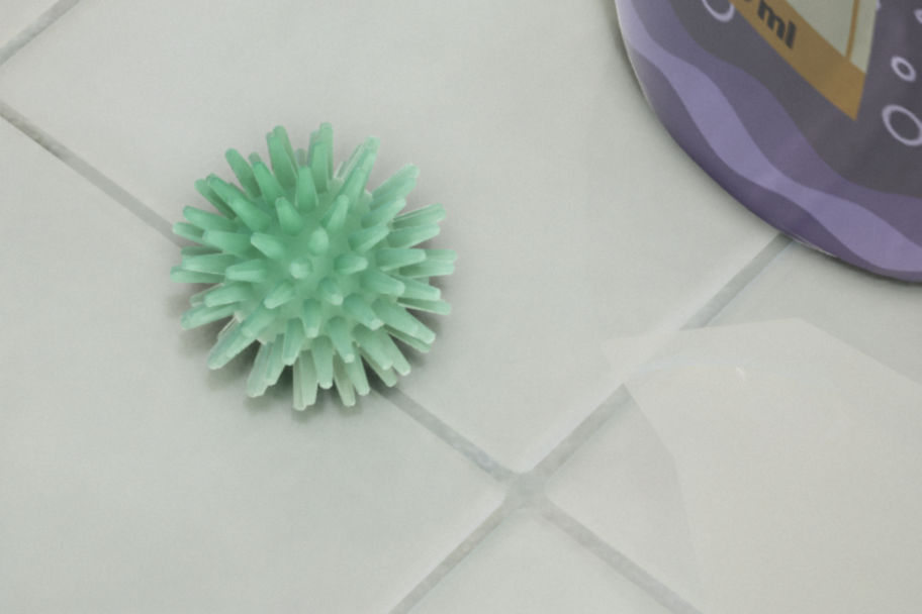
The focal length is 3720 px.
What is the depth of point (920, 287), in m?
0.536
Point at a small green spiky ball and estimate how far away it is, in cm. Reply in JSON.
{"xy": [329, 254], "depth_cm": 50.7}
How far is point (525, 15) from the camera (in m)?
0.569
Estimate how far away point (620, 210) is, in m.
0.546
